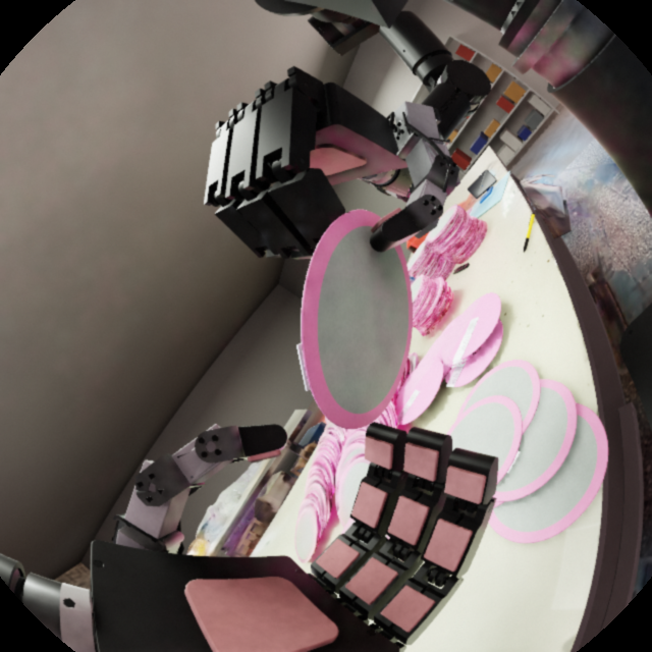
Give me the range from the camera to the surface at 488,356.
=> approximately 435 millimetres
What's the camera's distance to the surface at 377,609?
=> approximately 115 millimetres
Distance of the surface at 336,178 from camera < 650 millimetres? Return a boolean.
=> true
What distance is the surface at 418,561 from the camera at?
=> approximately 139 millimetres
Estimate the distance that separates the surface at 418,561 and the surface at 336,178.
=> approximately 361 millimetres
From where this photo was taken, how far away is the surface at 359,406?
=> approximately 201 millimetres
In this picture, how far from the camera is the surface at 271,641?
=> approximately 65 millimetres
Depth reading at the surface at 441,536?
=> approximately 125 millimetres
